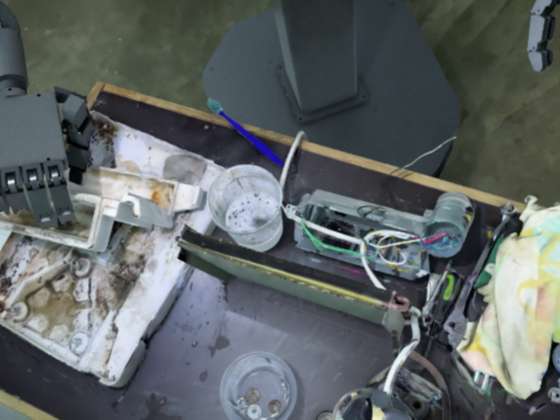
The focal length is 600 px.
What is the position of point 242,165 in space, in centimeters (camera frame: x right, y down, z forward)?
(-5.6, -6.6, 88.9)

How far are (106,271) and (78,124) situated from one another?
0.25 metres

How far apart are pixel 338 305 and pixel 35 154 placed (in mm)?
476

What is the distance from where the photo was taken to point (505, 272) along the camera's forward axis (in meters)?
0.84

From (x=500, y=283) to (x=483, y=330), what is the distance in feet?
0.23

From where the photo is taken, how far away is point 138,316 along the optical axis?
3.091 ft

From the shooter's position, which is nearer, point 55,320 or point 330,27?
point 55,320

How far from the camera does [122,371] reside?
88.2 cm

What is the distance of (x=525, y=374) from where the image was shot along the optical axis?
814 millimetres

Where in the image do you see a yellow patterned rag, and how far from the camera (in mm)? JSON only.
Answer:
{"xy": [535, 276], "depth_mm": 819}

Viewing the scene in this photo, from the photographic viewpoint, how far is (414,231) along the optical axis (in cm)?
86.0

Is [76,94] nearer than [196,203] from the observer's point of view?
Yes

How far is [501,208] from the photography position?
3.081 ft

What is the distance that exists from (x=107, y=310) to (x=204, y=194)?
0.25 meters

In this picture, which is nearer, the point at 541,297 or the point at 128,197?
the point at 541,297

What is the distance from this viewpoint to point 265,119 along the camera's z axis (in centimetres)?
148.0

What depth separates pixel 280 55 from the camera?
1.54 m

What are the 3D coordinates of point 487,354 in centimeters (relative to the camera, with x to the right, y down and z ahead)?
(28.5, 19.8, 83.7)
